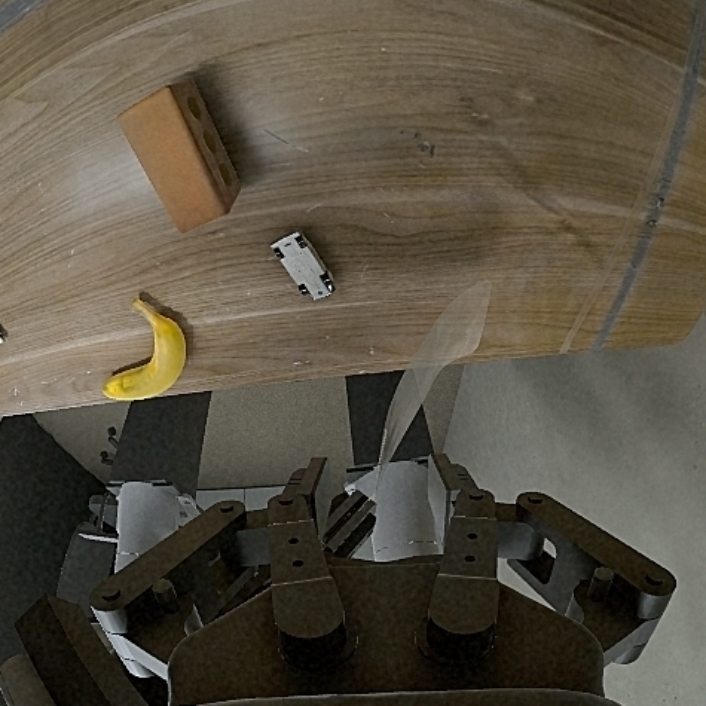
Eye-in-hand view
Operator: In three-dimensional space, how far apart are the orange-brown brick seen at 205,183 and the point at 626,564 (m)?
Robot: 0.270
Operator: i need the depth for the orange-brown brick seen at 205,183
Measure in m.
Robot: 0.208
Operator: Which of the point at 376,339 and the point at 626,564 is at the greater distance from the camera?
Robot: point at 376,339
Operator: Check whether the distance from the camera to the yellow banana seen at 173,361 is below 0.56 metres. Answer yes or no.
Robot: yes
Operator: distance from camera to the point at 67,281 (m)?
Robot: 0.294
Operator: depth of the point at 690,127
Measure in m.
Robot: 0.208
